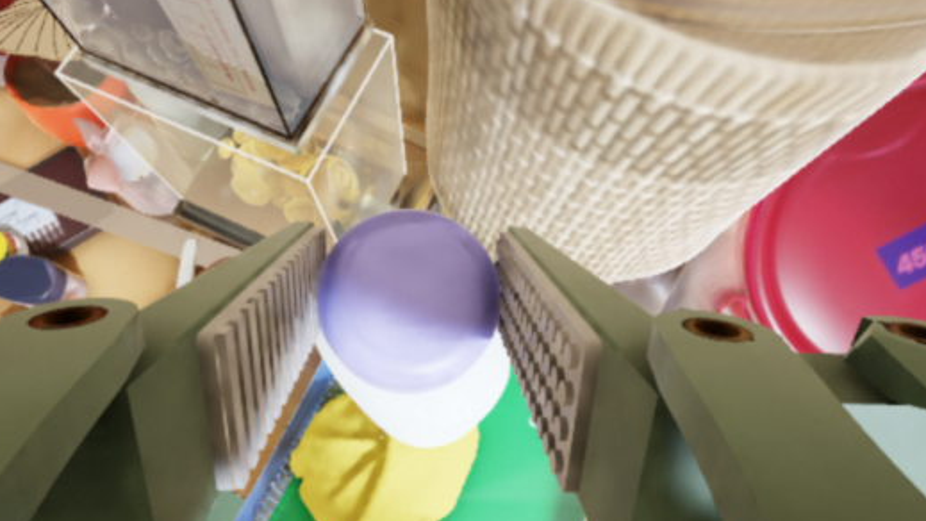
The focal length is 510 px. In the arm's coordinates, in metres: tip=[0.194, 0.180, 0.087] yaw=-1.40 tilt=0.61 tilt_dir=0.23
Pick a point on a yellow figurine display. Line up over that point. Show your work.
Yellow figurine display: at (286, 188)
Where the gripper would land: (422, 369)
Error right in the picture ~ -0.095 m
Error up in the picture ~ 0.125 m
Picture right, in the arm's axes = (cos(yaw), sin(yaw)) = (cos(-1.40), sin(-1.40)) = (0.170, -0.985)
Picture up, in the arm's axes = (-sin(yaw), cos(yaw)) = (0.985, 0.170)
Move = error right * picture right + error up * picture up = -0.095 * (0.170, -0.985) + 0.125 * (0.985, 0.170) = (0.107, 0.115) m
Target = tip + move = (0.194, 0.180) + (0.107, 0.115) = (0.301, 0.295) m
Length of the move = sqrt(0.107**2 + 0.115**2) = 0.157 m
Lined up before the move (within 0.02 m)? 0.157 >= 0.02, so no
